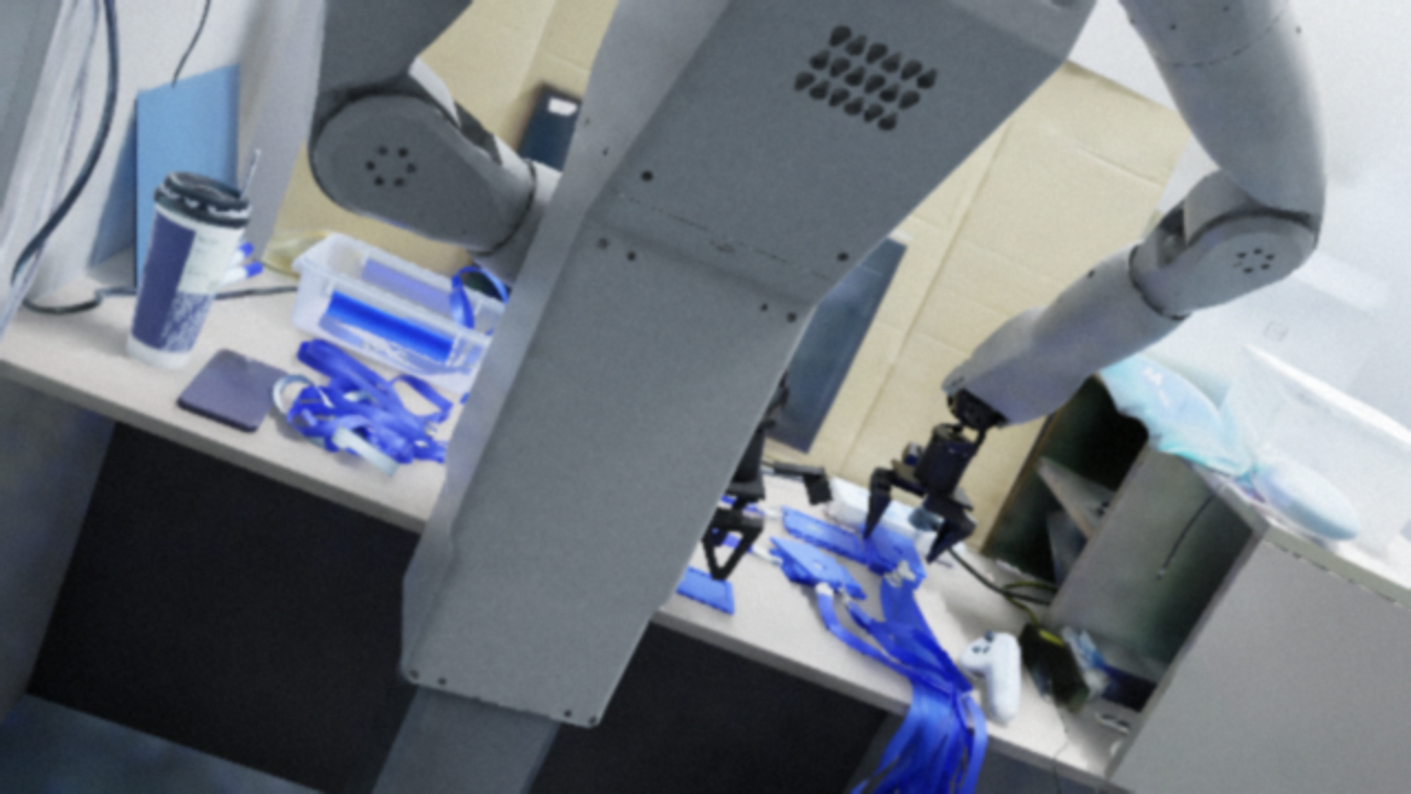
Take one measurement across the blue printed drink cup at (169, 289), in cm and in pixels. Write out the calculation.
Actual span ≈ 6.9 cm
Opposite edges: (139, 280), (211, 302)
Span in the image = √((211 − 139)² + (302 − 280)²) = 75 px
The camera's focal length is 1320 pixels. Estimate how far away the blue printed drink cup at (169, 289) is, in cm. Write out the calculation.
Distance = focal length × actual span ÷ span in the image = 1320 × 6.9 ÷ 75 = 121.4 cm
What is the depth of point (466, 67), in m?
1.661
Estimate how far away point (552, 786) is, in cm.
199.8
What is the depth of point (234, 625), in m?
1.882
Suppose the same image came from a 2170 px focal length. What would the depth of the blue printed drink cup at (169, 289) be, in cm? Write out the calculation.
Distance = focal length × actual span ÷ span in the image = 2170 × 6.9 ÷ 75 = 199.6 cm
